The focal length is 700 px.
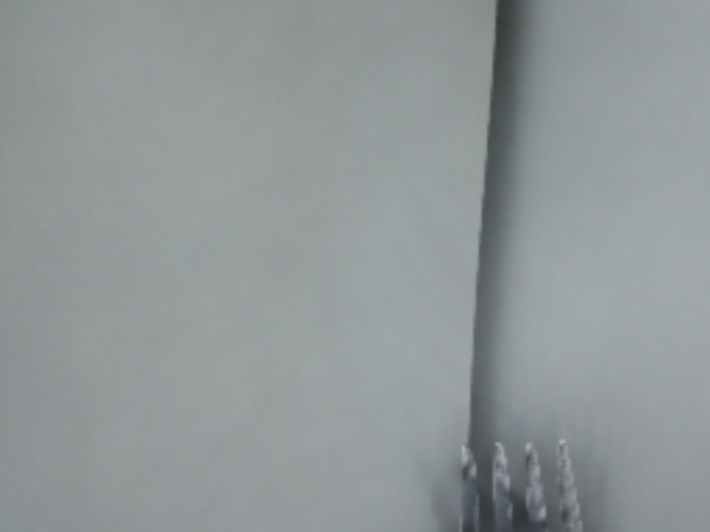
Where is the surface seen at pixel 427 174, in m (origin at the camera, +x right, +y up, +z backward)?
(0.011, 0.015, -0.109)

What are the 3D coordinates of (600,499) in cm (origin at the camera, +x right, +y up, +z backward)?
(4.4, -4.4, -11.9)

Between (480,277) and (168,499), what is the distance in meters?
0.08

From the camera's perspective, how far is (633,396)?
114mm

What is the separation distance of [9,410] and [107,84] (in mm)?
72

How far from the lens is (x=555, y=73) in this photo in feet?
0.35

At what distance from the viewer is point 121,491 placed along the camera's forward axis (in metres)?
0.14

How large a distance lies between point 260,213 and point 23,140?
0.05m

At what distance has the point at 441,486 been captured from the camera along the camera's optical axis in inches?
4.67

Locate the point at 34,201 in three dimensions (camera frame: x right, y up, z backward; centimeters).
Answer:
(-6.3, 1.2, -12.7)

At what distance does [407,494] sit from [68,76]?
9.9cm

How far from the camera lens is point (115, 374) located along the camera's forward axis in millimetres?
130

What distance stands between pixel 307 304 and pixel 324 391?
0.61 inches

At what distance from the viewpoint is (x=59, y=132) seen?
0.12 metres

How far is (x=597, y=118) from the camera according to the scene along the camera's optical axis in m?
0.11

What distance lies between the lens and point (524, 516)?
0.12m

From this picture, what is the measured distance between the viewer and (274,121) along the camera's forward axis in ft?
0.38

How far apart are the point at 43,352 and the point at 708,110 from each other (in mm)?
133
